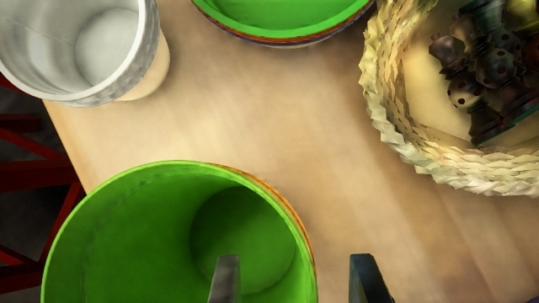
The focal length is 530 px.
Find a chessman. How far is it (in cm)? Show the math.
Pixel: (466, 89)
Endpoints: (443, 36), (495, 137)
Size in the image = sqrt((495 - 443)^2 + (137 - 36)^2) = 114 px
True size: about 6.7 cm
Depth = focal length * true size / size in the image = 530 * 6.7 / 114 = 31.1 cm
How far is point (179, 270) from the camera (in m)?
0.29
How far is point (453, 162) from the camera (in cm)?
30.6
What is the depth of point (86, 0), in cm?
30.9
